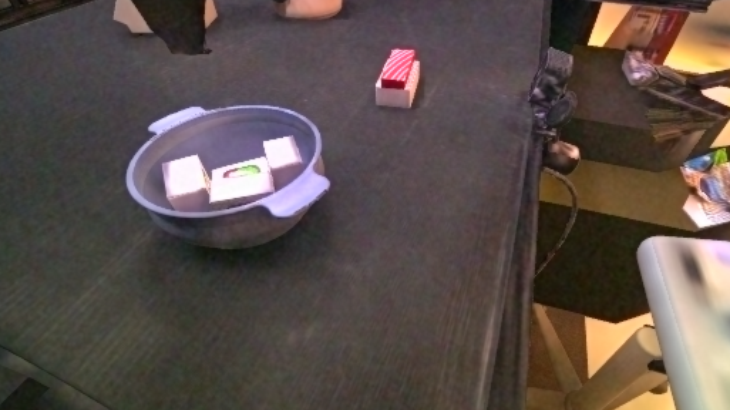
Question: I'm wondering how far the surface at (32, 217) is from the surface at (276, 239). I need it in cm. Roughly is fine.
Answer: 18cm.

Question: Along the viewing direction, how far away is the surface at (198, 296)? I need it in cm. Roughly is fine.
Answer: 24cm.

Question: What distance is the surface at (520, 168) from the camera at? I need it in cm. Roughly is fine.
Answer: 30cm.

